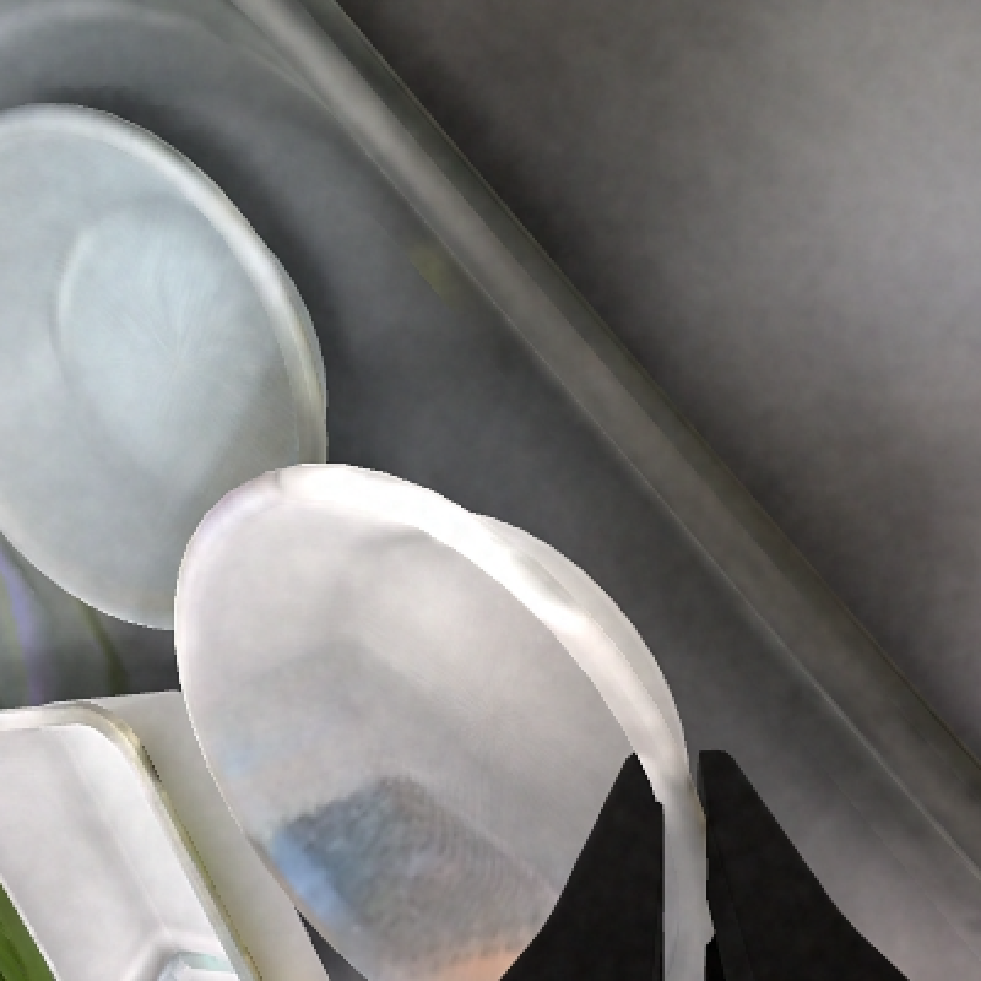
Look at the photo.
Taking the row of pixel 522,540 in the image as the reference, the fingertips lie below it.
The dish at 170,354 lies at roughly 15.6 cm from the camera.
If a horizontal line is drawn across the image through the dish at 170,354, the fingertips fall below it.
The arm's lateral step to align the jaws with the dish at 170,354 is 7.6 cm to the left.
